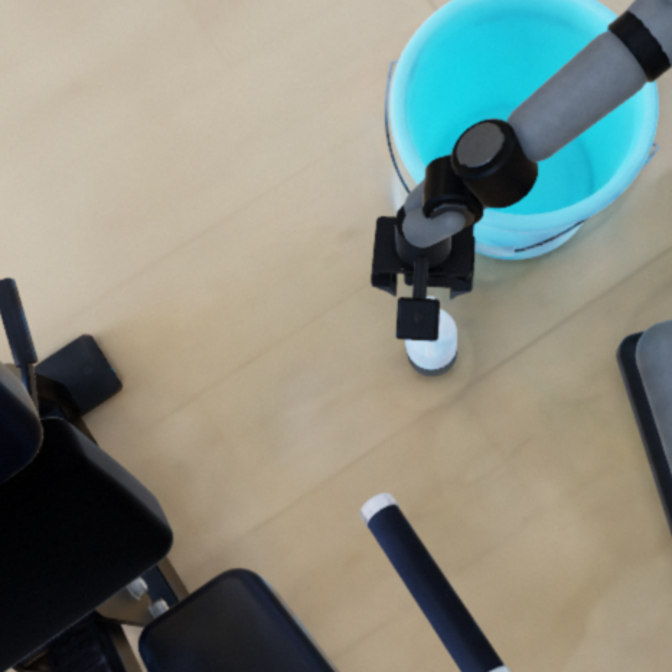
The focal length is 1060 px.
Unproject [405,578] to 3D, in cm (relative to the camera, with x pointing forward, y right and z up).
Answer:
(87.4, 5.8, -19.9)

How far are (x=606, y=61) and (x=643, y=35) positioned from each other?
0.122 ft

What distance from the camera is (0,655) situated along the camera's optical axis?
35.29 inches

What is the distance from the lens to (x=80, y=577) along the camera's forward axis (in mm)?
876

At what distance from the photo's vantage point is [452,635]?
2.743 ft

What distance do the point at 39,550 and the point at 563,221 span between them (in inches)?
27.54

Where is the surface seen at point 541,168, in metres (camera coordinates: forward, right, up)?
(1.527, 0.300, 0.244)

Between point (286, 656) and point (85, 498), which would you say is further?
point (286, 656)

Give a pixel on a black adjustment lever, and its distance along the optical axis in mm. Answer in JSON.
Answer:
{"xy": [25, 342], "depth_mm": 939}

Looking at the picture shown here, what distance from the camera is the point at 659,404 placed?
1264 mm

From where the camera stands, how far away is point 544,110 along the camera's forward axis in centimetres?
91.8

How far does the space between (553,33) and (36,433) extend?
91.2 centimetres

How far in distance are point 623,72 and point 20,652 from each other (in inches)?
27.89

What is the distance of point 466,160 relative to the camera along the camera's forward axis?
0.93 meters

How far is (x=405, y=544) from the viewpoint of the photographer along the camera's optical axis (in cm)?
88.3

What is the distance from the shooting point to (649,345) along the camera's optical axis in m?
1.27
